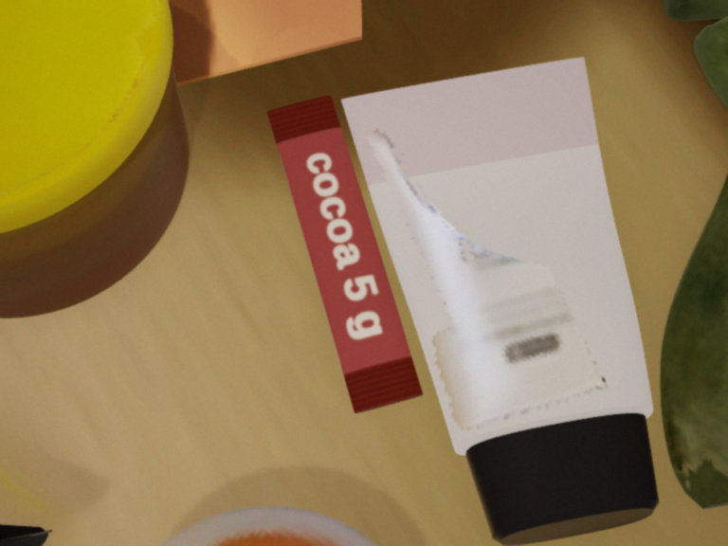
Estimate the camera's range to point (x=711, y=27).
16.8 inches
does point (x=63, y=116) sit closer to the lens than the flat red packet located at (x=353, y=255) does
True or false?
true
Between the flat red packet located at (x=353, y=255) and the white tube located at (x=529, y=332), how far is it?
2.1 inches
If you measured from the camera, would point (x=511, y=99) or point (x=625, y=498) be closer?
point (x=625, y=498)
